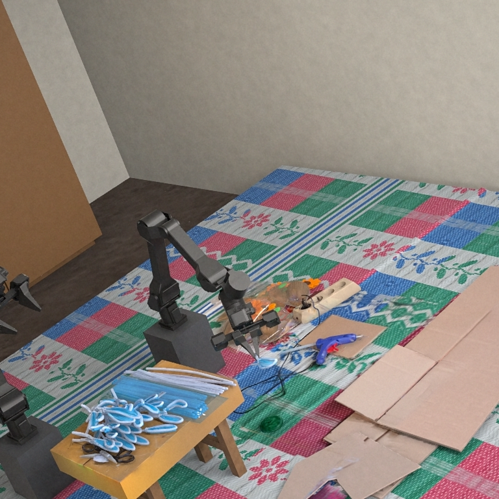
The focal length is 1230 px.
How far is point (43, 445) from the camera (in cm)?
328.4
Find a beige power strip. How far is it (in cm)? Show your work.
Pixel: (332, 296)
Edge pixels: (330, 285), (341, 302)
Size in pixels = √((341 - 330)² + (302 - 285)²) = 20 px
True size ≈ 6.5 cm
Depth = focal length · true size / size in pixels = 1230 · 6.5 / 20 = 399.8 cm
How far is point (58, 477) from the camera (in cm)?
333.0
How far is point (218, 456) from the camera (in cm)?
326.6
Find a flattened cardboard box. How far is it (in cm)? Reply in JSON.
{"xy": [454, 414], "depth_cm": 306.2}
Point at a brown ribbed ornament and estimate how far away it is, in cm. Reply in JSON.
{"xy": [291, 292], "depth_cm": 379.2}
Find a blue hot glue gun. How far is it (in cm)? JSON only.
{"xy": [328, 347], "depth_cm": 352.8}
